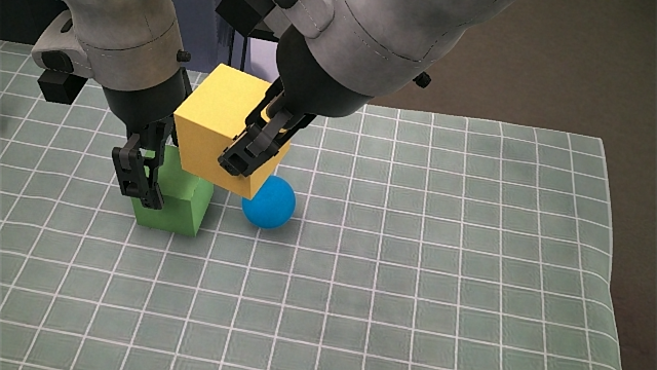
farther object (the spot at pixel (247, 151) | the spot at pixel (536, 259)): The spot at pixel (536, 259).
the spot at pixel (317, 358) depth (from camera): 68cm.
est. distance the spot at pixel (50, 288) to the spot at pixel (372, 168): 41cm.
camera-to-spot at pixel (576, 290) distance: 76cm.
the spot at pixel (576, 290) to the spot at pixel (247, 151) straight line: 48cm.
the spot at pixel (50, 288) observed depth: 71cm.
